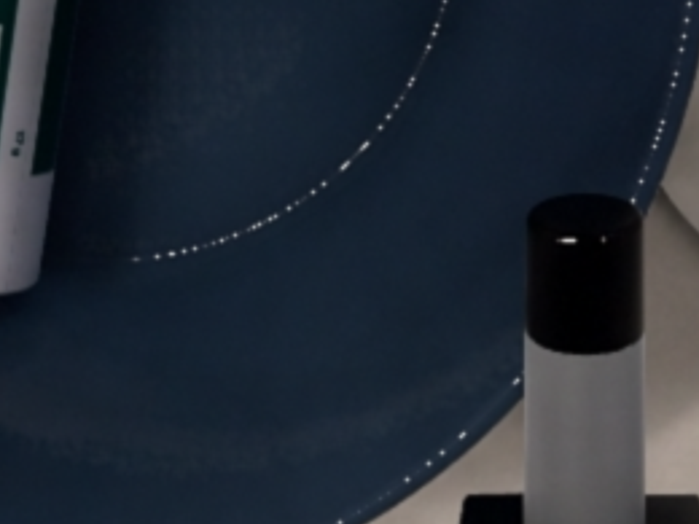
- Find which of point (x=151, y=264) and point (x=525, y=167) lies farther from the camera.
- point (x=151, y=264)
- how about point (x=47, y=149), is it farther than 0.1 m from the camera
Reply YES or NO.
- YES
- For point (x=383, y=358) and point (x=697, y=176), whose distance to the camera is larger?
- point (x=697, y=176)
- Guess how far point (x=133, y=122) is from the lens. Use m.
- 0.220 m
- How far from the camera would you say point (x=310, y=30) is, in m?
- 0.213 m
